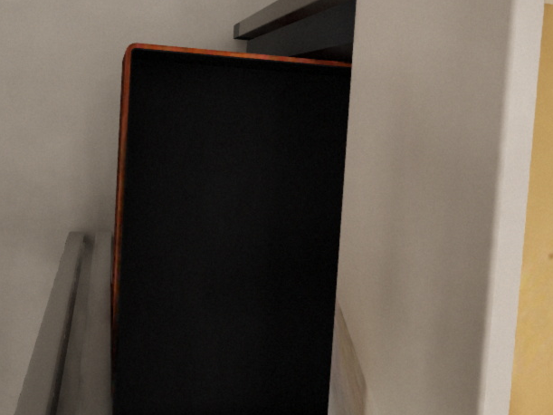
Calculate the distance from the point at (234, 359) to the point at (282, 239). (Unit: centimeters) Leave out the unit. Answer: 10.4
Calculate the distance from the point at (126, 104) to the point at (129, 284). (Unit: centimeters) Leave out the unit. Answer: 17.6
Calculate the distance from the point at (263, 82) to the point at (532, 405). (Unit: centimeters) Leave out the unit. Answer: 31.6
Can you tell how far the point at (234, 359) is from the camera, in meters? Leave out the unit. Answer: 0.571
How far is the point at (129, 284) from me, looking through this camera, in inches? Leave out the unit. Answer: 21.3
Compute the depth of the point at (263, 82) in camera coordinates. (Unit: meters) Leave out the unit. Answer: 0.540
